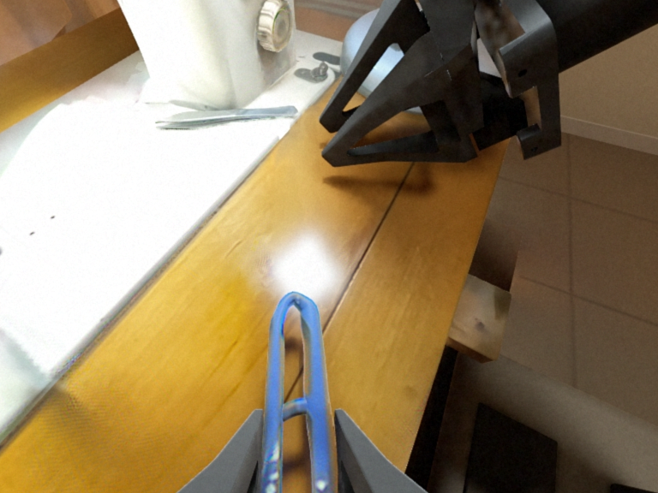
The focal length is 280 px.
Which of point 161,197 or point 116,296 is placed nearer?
point 116,296

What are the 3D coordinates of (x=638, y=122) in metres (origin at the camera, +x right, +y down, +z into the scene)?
(1.266, -0.529, 1.395)

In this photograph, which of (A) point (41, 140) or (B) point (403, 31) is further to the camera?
(A) point (41, 140)

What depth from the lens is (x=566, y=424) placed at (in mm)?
663

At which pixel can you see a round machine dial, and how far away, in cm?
(273, 32), 18.8 cm

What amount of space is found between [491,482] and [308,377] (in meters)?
0.688

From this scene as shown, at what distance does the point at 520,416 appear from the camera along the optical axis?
2.158ft

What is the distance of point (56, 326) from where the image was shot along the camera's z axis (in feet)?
0.389

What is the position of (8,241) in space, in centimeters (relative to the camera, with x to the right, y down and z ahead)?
(-18.4, -0.3, 13.5)

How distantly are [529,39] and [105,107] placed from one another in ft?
0.863

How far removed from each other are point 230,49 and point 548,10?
167 mm

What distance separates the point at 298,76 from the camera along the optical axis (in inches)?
9.39

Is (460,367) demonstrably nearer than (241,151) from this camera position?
No

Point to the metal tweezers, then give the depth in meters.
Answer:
(206, 117), 0.193 meters

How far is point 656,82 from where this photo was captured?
49.98 inches

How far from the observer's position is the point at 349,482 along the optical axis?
0.086 meters

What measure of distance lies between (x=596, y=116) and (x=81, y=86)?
1.860m

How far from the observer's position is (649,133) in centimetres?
141.8

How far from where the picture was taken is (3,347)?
0.364ft
